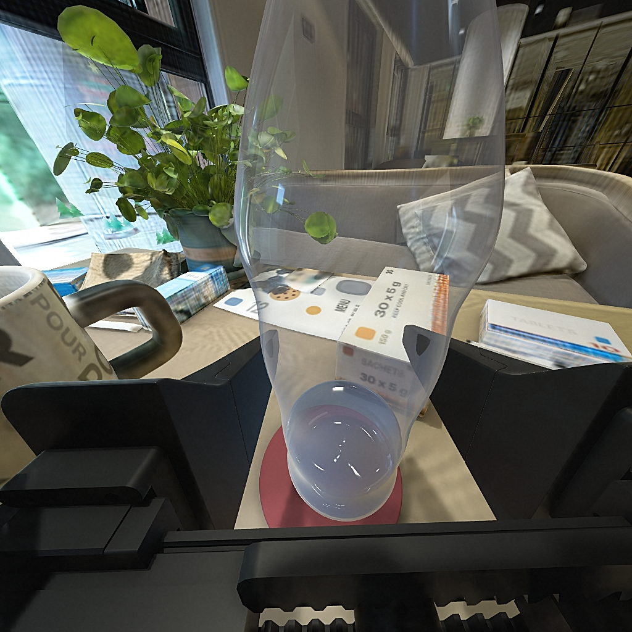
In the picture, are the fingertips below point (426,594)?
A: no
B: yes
A
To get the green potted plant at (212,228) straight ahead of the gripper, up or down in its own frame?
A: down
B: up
B
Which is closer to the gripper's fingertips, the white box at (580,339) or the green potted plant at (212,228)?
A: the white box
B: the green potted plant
A
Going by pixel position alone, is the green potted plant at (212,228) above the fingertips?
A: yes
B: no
A
